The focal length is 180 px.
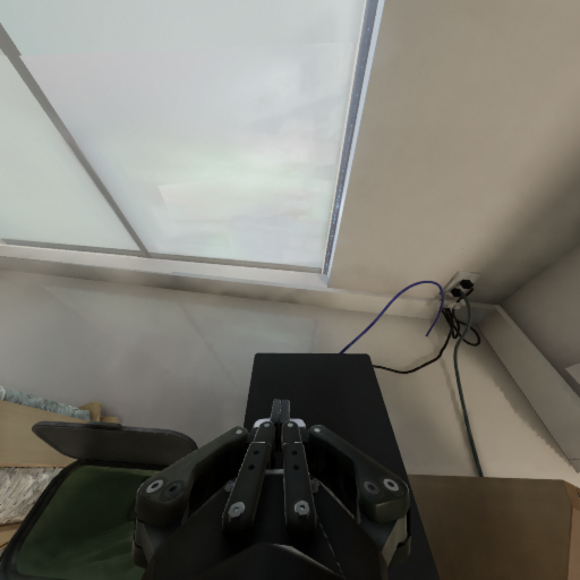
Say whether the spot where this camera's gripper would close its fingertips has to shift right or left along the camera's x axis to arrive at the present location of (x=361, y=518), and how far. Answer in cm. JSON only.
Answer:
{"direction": "right", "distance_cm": 4.0}

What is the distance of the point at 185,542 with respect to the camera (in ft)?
0.219

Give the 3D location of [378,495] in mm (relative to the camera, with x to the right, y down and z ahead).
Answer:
(39, 91, 80)

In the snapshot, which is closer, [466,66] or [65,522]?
[65,522]

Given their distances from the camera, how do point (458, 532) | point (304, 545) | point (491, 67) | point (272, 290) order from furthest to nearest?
point (272, 290) > point (491, 67) > point (458, 532) > point (304, 545)

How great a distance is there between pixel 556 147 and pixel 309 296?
0.693 metres

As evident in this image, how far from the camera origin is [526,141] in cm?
37.3

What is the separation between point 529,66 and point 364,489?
25.68 inches

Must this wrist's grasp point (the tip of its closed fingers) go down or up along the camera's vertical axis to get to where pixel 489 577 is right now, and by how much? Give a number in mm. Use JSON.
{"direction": "down", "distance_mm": 167}

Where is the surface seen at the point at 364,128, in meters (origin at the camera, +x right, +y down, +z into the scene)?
(0.164, -0.356, 0.397)

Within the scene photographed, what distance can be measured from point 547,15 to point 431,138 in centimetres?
17.3

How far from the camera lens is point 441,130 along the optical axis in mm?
381

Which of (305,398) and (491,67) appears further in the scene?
(491,67)

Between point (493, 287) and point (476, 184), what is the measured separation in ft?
1.333

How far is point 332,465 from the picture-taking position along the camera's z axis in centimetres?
11.6

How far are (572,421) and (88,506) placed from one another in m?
1.080

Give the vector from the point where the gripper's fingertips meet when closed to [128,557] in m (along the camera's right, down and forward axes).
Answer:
(-0.236, 0.293, 0.102)

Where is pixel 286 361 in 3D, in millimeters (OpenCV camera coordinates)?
(-7, 122, 303)

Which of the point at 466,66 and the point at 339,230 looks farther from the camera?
the point at 339,230

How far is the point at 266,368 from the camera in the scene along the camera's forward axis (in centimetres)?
29.6

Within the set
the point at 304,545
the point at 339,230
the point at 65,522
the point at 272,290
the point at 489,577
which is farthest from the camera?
the point at 272,290

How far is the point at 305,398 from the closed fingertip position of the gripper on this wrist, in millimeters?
110

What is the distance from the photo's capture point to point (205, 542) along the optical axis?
66 mm

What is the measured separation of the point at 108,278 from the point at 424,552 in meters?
1.313

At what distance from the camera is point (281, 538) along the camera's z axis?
67 millimetres

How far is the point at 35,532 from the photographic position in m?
0.259

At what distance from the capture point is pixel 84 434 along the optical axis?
0.830 ft
